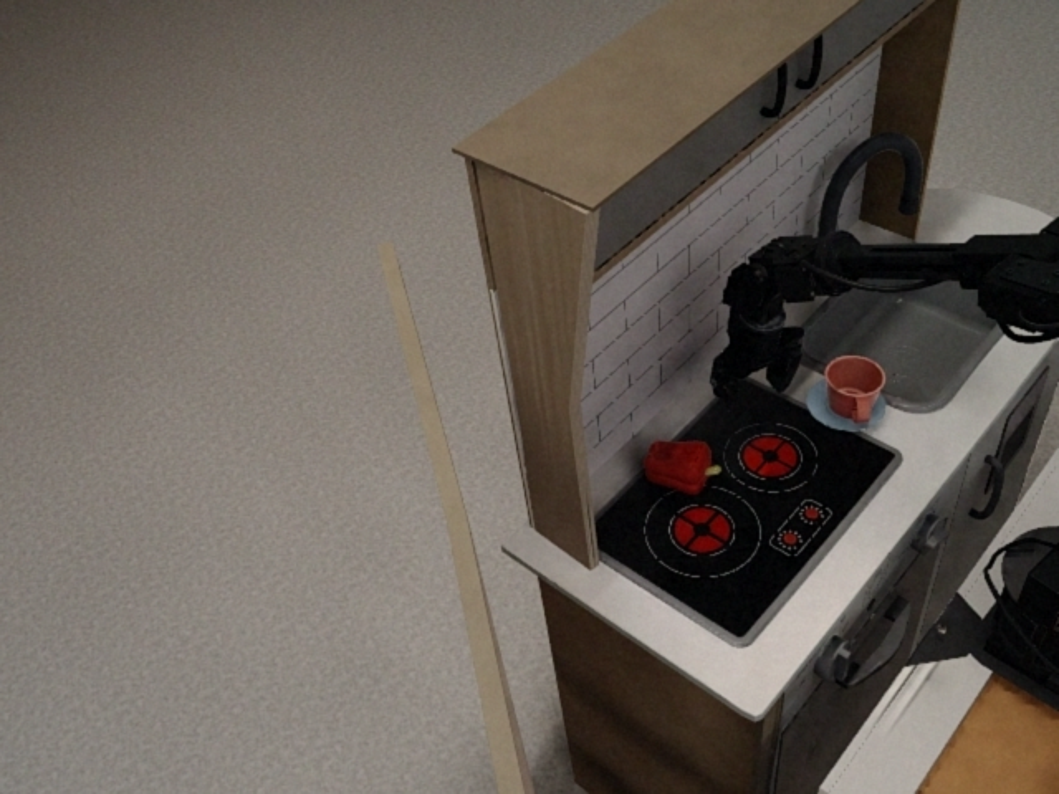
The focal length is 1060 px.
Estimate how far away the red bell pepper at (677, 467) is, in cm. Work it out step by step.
Real span ≈ 7.3 cm
Opposite edges: (643, 466), (721, 469)
Span in pixels = sqrt((721 - 643)^2 + (469 - 466)^2) = 78 px
Distance = focal length * real span / span in pixels = 1060 * 7.3 / 78 = 99.2 cm
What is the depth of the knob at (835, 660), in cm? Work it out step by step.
Real span ≈ 4.0 cm
Opposite edges: (825, 681), (845, 640)
Span in pixels = sqrt((845 - 825)^2 + (681 - 640)^2) = 46 px
Distance = focal length * real span / span in pixels = 1060 * 4.0 / 46 = 92.2 cm
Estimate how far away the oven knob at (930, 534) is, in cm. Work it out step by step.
Real span ≈ 4.1 cm
Opposite edges: (918, 554), (942, 517)
Span in pixels = sqrt((942 - 918)^2 + (554 - 517)^2) = 44 px
Distance = focal length * real span / span in pixels = 1060 * 4.1 / 44 = 98.8 cm
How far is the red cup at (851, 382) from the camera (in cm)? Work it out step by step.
Real span ≈ 6.4 cm
Opposite edges: (839, 415), (862, 357)
Span in pixels = sqrt((862 - 839)^2 + (415 - 357)^2) = 62 px
Distance = focal length * real span / span in pixels = 1060 * 6.4 / 62 = 109.4 cm
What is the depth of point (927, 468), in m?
1.027
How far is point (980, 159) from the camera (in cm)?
229.9
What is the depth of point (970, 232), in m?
1.266
